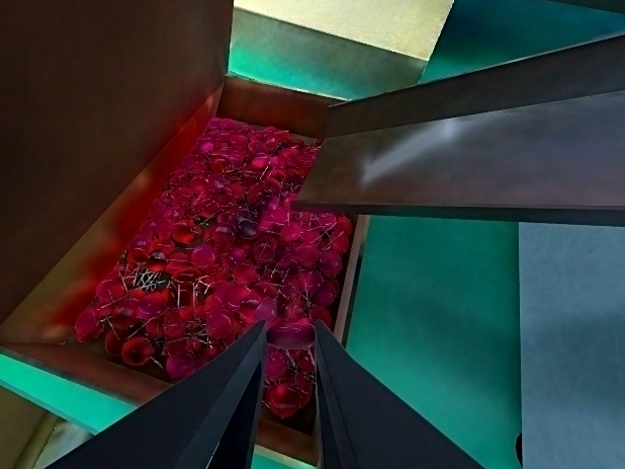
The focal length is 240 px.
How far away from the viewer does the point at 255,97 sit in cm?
24.0

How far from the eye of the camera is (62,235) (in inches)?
5.30

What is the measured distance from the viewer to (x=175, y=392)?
0.05 meters

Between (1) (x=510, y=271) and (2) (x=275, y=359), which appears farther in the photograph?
(1) (x=510, y=271)

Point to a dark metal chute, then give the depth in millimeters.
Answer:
[437,157], 77 millimeters

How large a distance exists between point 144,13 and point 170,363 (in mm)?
200

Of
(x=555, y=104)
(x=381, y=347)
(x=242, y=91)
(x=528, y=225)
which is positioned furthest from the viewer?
(x=242, y=91)

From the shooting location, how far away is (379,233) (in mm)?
230

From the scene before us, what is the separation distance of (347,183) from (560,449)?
0.18 meters

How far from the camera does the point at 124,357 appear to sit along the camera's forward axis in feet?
0.54

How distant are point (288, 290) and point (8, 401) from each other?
393 millimetres

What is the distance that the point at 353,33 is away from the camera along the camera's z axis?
23.0 cm

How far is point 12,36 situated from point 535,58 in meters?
0.15

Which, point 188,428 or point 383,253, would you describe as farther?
point 383,253

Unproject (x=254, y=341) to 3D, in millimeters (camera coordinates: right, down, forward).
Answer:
(-18, 32, 74)

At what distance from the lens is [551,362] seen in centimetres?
15.8

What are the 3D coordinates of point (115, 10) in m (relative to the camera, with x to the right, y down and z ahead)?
(-0.084, -0.095, 0.092)

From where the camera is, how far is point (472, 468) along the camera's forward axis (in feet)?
0.11
